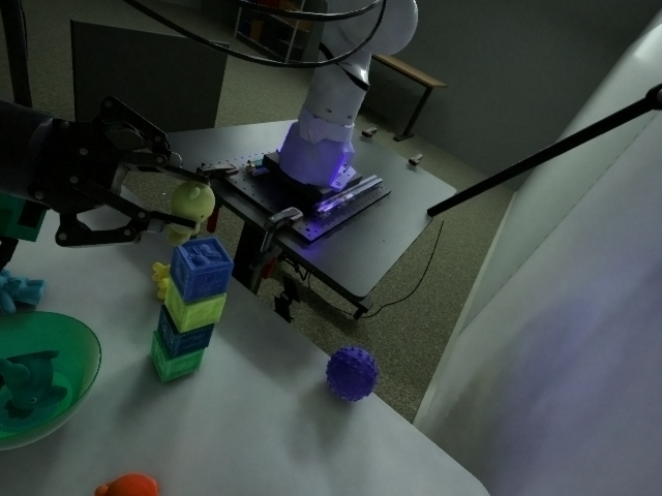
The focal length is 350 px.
Could you work out the distance between the dark blue cube at (199, 338) and the purple ball at (352, 376) in mm? Number only.
Answer: 234
Depth reading at the green cube at (184, 362) in mm? Number only.
Answer: 496
Which is further off, the lime cube at (188, 319) or the purple ball at (352, 376)?
Answer: purple ball
In this picture, how far from the camera is the yellow-green animal toy at (199, 205) in mm? Number only.
Answer: 325
Find the real distance, not the image one, between the green cube at (184, 362) and the lime cube at (188, 319). (Unit: mm) Number only.
Answer: 94
Is it the dark green toy at (27, 391) or the surface at (138, 383) that's closer to the camera?
Answer: dark green toy at (27, 391)
